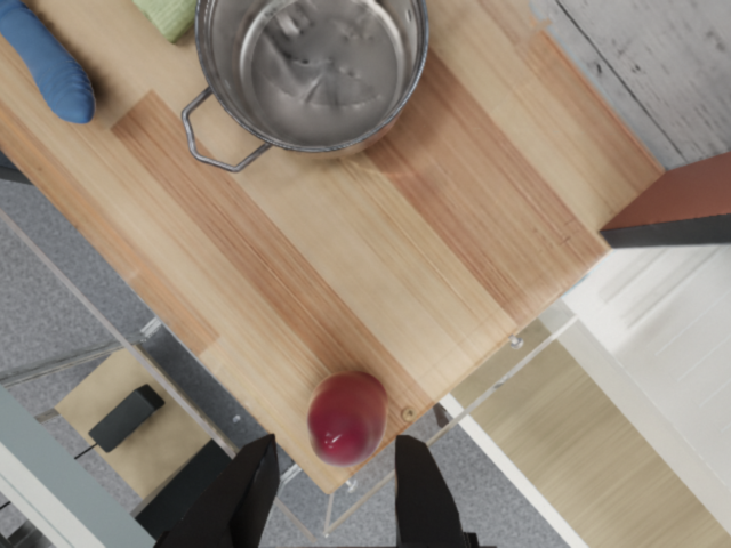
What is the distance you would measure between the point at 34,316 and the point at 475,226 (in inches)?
42.44

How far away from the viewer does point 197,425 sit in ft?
2.378

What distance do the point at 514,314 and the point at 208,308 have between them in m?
0.161

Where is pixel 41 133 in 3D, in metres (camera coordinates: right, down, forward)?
(-0.164, -0.072, 0.178)

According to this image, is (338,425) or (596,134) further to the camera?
(596,134)

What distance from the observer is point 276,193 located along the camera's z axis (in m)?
0.172

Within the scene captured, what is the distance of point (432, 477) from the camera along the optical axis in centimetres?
10.4

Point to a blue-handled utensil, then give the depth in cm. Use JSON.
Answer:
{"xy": [61, 94], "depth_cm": 15.5}

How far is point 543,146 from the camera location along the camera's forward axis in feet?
0.529

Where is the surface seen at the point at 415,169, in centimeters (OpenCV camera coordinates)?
(2.6, -5.4, 16.6)

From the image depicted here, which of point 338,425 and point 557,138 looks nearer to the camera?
point 338,425

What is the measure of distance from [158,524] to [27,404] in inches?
23.49

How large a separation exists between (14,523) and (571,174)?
1.364m

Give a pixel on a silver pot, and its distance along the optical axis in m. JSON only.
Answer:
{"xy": [362, 71], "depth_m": 0.164}

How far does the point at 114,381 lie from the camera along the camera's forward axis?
2.401 ft

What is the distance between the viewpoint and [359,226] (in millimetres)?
170

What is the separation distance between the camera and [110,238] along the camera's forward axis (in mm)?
179

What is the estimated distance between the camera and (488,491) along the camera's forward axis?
77.9cm

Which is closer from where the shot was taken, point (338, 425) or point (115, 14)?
point (338, 425)
